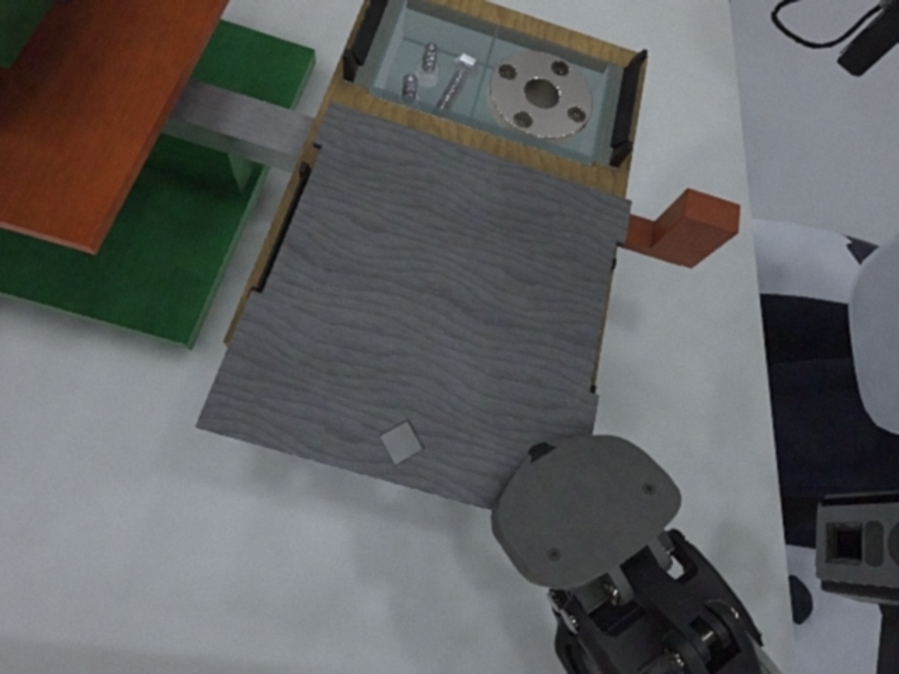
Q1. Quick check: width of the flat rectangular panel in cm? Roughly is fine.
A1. approx. 13 cm

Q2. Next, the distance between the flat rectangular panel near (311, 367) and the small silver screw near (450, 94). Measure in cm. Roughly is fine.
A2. approx. 18 cm

